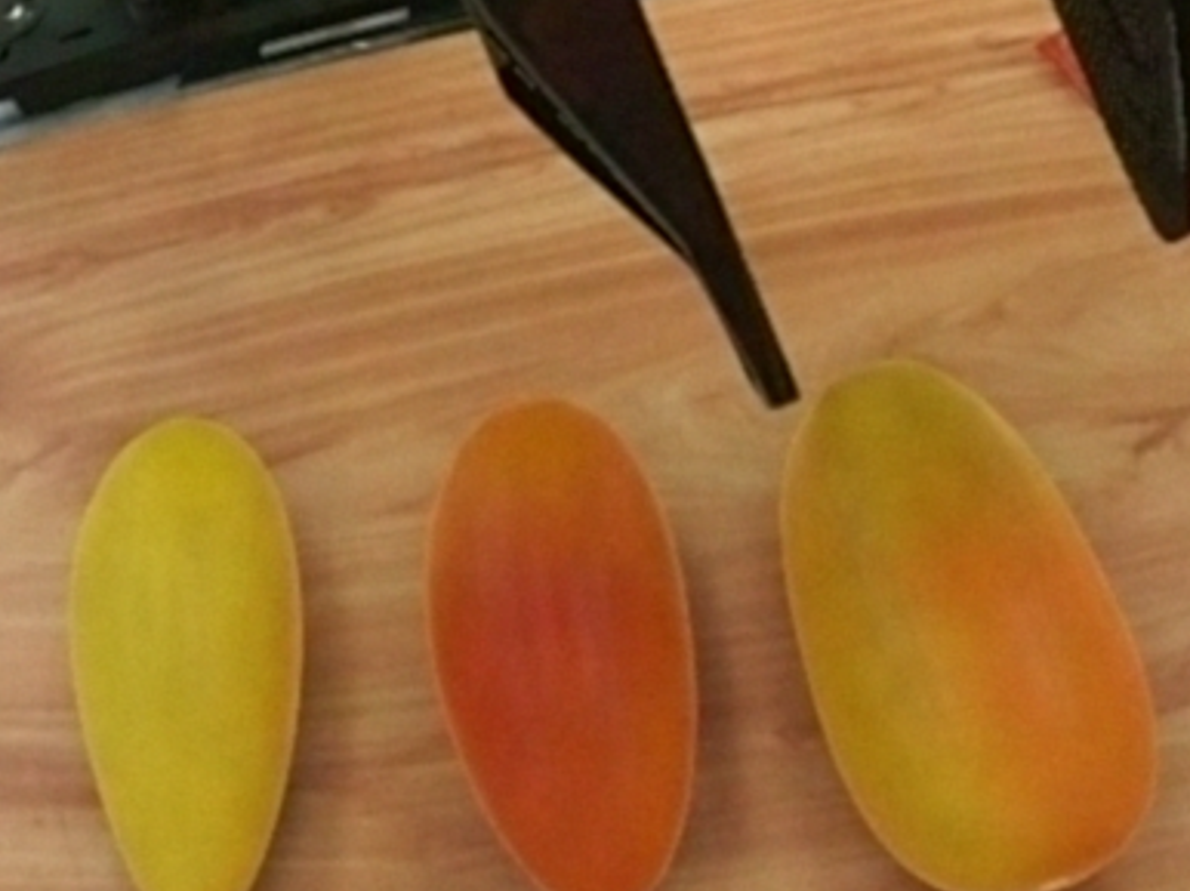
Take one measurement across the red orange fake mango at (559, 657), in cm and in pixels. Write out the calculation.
Actual span ≈ 5.2 cm
Endpoints: (435, 675), (690, 639)
Span in pixels = √((690 − 435)² + (675 − 639)²) = 258 px
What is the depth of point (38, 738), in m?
0.291
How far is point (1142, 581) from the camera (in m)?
0.283
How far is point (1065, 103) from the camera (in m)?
0.380
